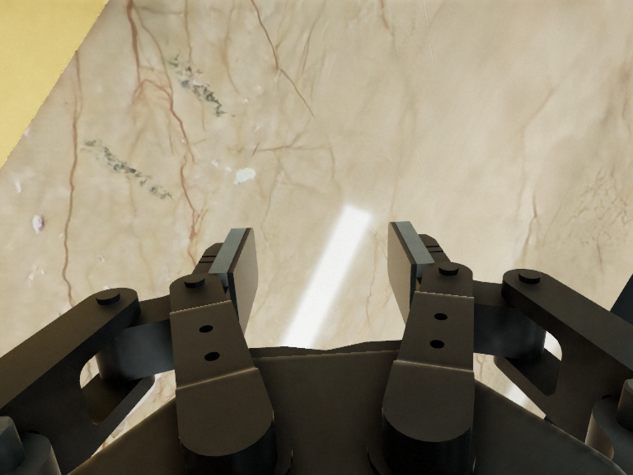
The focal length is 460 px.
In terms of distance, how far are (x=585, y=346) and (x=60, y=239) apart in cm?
23.4

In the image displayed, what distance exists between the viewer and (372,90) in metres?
0.252

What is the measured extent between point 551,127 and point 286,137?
17.6cm

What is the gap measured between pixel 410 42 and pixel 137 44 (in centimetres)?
13.8

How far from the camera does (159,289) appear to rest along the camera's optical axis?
25.7 cm

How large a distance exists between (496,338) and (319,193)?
167 mm

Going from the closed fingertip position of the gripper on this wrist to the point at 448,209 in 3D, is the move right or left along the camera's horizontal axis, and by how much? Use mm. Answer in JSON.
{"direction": "right", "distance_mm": 83}

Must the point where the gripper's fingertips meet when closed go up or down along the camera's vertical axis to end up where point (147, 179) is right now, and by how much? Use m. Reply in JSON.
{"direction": "up", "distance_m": 0.035}

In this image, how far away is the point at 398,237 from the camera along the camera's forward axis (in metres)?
0.138

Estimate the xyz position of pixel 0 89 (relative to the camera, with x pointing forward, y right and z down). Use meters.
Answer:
(0.207, -0.136, -0.064)

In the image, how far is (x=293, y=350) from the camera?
0.293ft

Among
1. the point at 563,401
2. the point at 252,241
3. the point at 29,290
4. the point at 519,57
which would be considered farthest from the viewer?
the point at 519,57

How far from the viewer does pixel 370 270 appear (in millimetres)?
289

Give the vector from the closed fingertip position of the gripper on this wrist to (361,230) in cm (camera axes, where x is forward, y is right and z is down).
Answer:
(12.3, 2.5, -1.1)

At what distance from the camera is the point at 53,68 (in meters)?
0.210

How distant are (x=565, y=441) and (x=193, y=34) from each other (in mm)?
222

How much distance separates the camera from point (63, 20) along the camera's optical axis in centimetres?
20.5

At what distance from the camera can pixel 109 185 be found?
23.3 centimetres

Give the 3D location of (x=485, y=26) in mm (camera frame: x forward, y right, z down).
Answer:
(257, 97, -120)

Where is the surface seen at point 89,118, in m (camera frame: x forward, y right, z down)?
(0.221, -0.106, -0.056)

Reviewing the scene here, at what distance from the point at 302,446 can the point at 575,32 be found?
0.305 metres

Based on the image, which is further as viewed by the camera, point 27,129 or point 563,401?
point 27,129

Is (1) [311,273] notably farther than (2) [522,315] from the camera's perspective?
Yes

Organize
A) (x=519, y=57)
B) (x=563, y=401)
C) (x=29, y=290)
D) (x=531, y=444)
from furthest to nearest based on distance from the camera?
(x=519, y=57)
(x=29, y=290)
(x=563, y=401)
(x=531, y=444)

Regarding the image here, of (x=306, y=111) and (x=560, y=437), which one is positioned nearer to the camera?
(x=560, y=437)

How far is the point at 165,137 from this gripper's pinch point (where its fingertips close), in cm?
12.2

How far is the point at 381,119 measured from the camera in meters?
0.258
